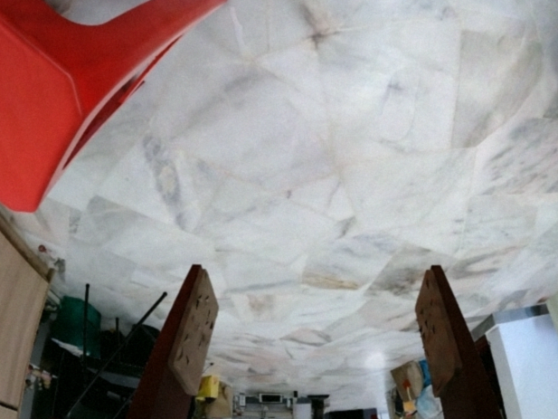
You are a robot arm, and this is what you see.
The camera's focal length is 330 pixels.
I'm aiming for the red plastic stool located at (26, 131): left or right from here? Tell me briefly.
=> Hmm, left.
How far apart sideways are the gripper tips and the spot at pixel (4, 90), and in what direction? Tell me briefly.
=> Estimate: 12.1 inches left.
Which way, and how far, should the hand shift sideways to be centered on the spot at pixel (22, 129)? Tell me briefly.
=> 12.2 inches left.
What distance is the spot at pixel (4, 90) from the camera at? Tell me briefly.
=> Roughly 7.5 inches from the viewpoint.
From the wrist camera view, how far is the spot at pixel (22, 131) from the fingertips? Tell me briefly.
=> Estimated at 13.9 inches.
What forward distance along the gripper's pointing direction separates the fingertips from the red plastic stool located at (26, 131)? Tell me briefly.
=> I'd say 6.4 inches.
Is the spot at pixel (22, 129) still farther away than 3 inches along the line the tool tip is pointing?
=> Yes.
